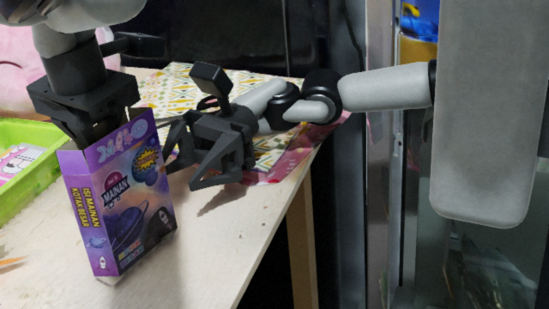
(1) So how far away from us is the purple printed cardboard box located at (112, 231) in this picture?
Solution: roughly 72.2 centimeters
(2) Give me the depth of the spot at pixel (462, 10).
Solution: roughly 53.1 centimeters
(3) camera to the spot at pixel (293, 142) distance pls
Solution: roughly 97.0 centimeters
(4) How far from the camera would you say the spot at pixel (502, 34) is?
Solution: roughly 52.8 centimeters
